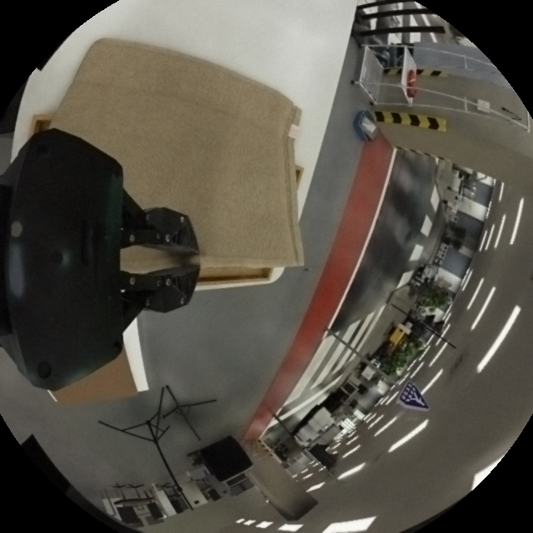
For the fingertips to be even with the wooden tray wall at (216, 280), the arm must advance 19.3 cm.
